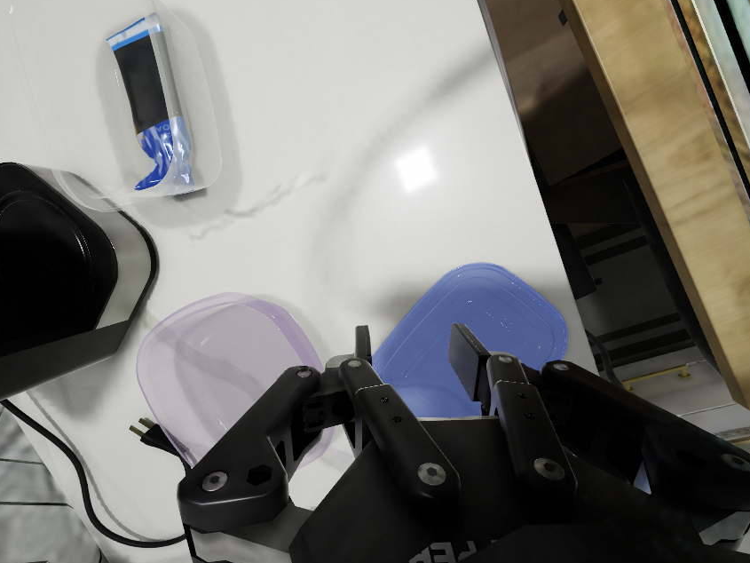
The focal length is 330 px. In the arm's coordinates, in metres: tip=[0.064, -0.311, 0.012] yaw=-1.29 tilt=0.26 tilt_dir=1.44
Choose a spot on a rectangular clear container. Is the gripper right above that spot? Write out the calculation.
Rectangular clear container: pixel (90, 162)
Spot straight below the gripper: (418, 298)
Offset right in the picture ≈ -0.251 m
Offset up in the picture ≈ 0.106 m
Picture right, in the arm's axes = (cos(yaw), sin(yaw)) = (cos(-1.29), sin(-1.29)) = (0.277, -0.961)
Picture up, in the arm's axes = (-sin(yaw), cos(yaw)) = (0.961, 0.277)
Move = offset right * picture right + offset up * picture up = -0.251 * (0.277, -0.961) + 0.106 * (0.961, 0.277) = (0.032, 0.271) m
Target = tip + move = (0.064, -0.311) + (0.032, 0.271) = (0.096, -0.040) m
Length of the move = sqrt(0.032^2 + 0.271^2) = 0.273 m
Lined up (within 0.02 m)? 0.273 >= 0.02, so no
